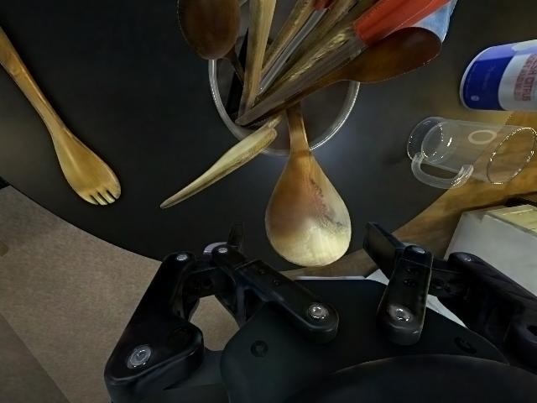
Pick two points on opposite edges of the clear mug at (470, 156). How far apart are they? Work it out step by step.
Actual span ~ 9.9 cm
Edges: (468, 179), (474, 121)
Span in pixels = sqrt((474 - 468)**2 + (179 - 121)**2) = 58 px
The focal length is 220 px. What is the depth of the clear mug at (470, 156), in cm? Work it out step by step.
Depth = focal length * actual span / span in pixels = 220 * 9.9 / 58 = 37.6 cm
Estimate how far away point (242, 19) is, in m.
0.228
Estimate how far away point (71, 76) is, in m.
0.280
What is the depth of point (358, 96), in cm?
38.8
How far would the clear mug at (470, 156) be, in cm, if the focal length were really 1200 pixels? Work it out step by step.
Depth = focal length * actual span / span in pixels = 1200 * 9.9 / 58 = 204.8 cm
